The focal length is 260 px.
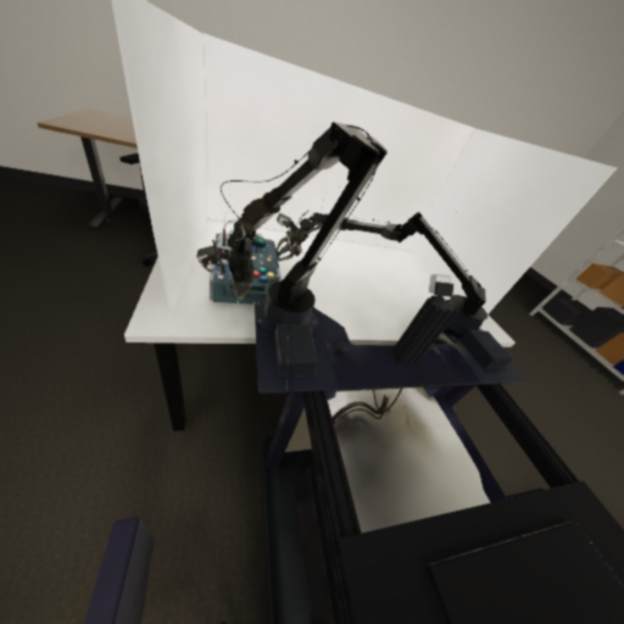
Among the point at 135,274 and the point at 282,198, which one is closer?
the point at 282,198

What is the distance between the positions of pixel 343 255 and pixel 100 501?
1389 mm

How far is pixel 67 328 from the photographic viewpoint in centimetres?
143.9

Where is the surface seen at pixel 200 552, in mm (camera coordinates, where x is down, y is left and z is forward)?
(857, 397, 923)

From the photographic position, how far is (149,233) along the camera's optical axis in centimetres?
231.5

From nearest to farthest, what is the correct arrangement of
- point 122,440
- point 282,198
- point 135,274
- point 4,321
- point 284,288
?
point 282,198 → point 284,288 → point 122,440 → point 4,321 → point 135,274

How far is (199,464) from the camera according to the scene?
1117mm

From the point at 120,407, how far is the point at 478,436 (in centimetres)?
196.1

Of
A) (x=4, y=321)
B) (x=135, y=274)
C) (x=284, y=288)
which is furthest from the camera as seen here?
(x=135, y=274)

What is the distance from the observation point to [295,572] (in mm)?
774

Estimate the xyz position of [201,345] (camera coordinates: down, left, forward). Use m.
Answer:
(0.203, 0.668, 1.572)

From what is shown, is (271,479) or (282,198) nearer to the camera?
(282,198)

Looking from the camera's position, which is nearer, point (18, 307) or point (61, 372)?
point (61, 372)

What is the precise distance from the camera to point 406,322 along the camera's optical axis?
989mm

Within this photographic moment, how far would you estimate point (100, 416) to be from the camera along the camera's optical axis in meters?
1.16

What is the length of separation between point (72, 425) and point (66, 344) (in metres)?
0.49

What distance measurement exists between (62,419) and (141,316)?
0.86m

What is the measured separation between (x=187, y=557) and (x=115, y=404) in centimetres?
71.6

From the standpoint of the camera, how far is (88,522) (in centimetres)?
91.1

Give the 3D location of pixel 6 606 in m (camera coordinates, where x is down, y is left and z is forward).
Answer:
(0.849, 0.881, 0.748)

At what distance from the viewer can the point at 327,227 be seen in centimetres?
50.7

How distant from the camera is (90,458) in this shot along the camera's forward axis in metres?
1.04

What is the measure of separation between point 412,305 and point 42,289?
2.14 m
